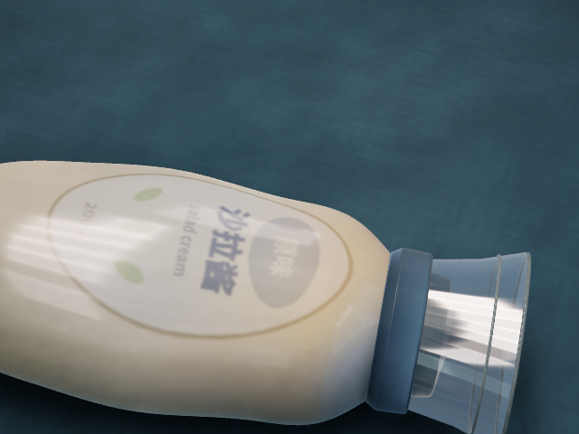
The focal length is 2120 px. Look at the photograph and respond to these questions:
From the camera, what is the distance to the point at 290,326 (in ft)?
1.77

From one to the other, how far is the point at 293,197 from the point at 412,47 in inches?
2.91

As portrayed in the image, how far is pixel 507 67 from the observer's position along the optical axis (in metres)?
0.66

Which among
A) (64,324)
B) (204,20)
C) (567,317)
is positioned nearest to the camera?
(64,324)

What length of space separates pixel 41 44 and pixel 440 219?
136 mm

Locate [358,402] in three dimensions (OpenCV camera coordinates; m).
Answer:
(0.018, 0.049, 0.559)

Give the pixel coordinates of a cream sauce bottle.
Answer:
[270, 332]

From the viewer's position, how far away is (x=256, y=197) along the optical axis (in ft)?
1.84

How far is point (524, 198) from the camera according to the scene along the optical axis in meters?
0.63

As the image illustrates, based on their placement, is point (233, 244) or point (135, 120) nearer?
point (233, 244)

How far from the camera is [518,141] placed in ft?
2.11

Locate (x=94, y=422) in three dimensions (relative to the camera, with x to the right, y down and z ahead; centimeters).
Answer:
(-5.2, 5.5, 56.8)

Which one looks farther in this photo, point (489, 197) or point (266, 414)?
point (489, 197)

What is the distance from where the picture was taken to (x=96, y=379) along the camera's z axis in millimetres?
545

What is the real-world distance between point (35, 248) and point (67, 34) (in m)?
0.13

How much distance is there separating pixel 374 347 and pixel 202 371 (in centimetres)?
4.5

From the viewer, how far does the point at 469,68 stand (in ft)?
2.17

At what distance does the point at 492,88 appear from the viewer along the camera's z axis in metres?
0.66
